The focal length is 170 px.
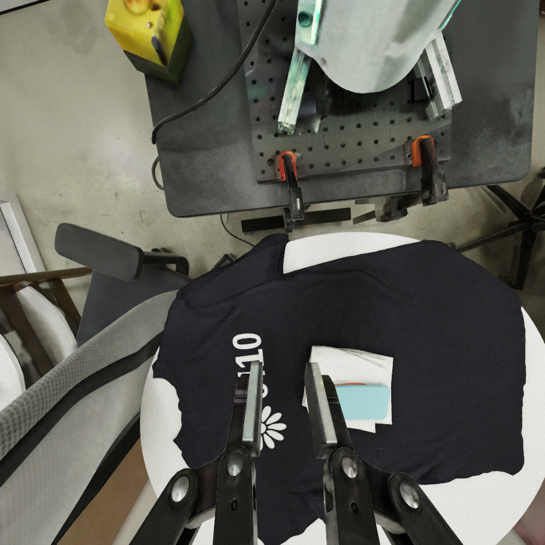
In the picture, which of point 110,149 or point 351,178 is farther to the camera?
point 110,149

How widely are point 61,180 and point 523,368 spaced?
204.0 cm

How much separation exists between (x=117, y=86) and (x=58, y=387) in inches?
60.83

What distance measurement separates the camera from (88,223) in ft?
3.493

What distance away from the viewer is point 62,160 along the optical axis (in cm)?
102.4

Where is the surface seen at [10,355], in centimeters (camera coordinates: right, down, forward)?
(-81.6, 25.9, 53.8)

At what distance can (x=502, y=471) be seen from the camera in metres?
0.382

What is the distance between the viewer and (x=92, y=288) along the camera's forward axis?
25.40 inches

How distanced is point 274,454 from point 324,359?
26.1 centimetres

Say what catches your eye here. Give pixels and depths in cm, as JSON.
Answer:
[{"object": "stop button", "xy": [158, 26], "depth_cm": 21.7}]

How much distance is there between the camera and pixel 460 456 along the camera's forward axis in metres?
0.377

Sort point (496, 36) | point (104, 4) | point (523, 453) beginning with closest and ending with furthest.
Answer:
point (496, 36) < point (523, 453) < point (104, 4)

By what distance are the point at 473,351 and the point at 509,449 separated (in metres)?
0.248

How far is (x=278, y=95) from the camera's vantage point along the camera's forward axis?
26.1 centimetres

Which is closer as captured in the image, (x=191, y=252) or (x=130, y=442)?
(x=130, y=442)

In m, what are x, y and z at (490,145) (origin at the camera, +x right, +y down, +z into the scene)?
(0.349, -0.203, 0.276)

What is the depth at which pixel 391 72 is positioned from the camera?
0.686ft

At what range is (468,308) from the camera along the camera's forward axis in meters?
0.339
